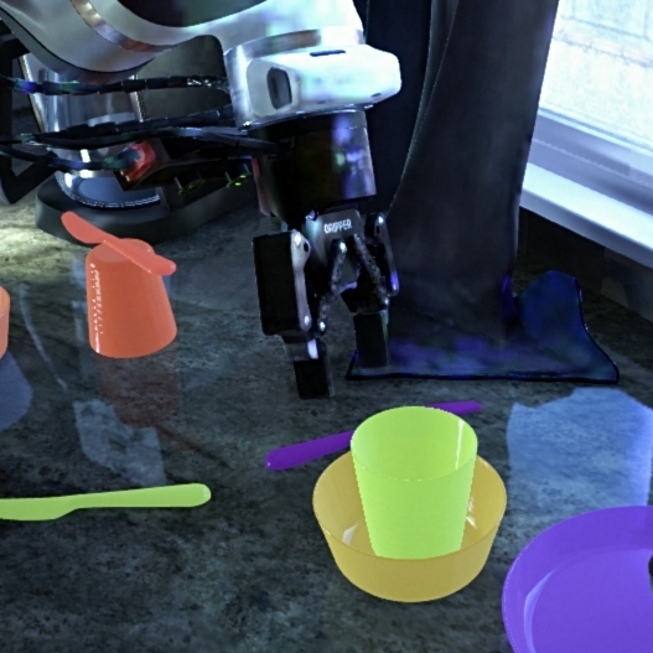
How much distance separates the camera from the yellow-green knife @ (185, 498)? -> 29.3 in.
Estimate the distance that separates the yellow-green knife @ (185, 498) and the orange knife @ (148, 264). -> 8.6 in.
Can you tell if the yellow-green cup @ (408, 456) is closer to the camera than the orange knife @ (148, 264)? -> Yes.
